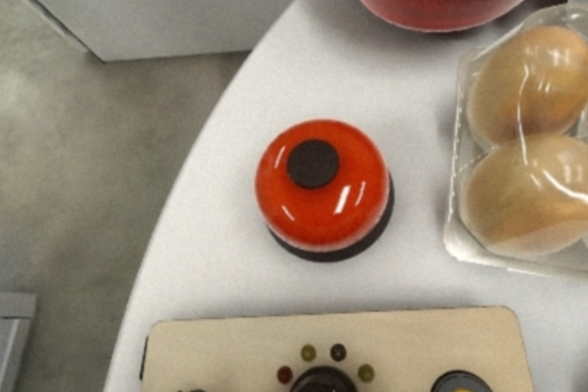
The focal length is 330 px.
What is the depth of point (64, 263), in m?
1.013
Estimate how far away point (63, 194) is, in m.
1.103
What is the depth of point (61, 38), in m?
1.379
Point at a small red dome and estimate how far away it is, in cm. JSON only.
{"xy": [334, 206], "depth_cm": 13.9}
